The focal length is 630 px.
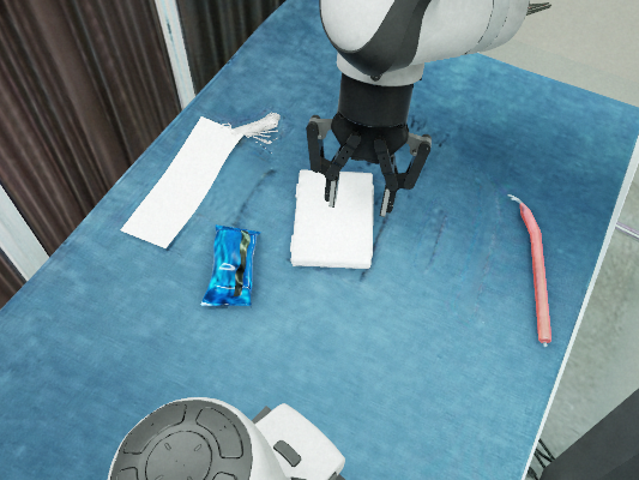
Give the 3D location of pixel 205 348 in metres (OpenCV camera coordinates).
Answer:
(-0.128, 0.122, 0.710)

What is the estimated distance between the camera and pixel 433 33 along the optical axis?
18.26 inches

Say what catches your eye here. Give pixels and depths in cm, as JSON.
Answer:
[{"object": "long red stick", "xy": [535, 237], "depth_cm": 77.5}, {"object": "white bookmark", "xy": [198, 172], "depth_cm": 84.7}]

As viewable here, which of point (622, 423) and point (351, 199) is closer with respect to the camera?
point (351, 199)

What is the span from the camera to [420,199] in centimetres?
82.3

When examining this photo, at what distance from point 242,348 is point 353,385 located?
13.0 cm

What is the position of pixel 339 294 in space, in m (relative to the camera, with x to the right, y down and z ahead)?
(0.024, 0.065, 0.746)

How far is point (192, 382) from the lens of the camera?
27.10 inches

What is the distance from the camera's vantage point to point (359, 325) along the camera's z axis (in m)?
0.724

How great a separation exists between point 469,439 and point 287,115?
0.504 metres

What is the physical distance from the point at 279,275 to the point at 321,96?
307 millimetres

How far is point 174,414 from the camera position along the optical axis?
1.033ft

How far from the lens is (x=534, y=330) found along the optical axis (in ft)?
2.360

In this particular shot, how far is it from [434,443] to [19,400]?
0.442 metres

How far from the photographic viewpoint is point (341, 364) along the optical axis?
2.292ft

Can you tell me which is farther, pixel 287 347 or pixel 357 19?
pixel 287 347

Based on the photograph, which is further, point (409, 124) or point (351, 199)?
point (409, 124)

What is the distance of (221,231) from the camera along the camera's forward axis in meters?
0.765
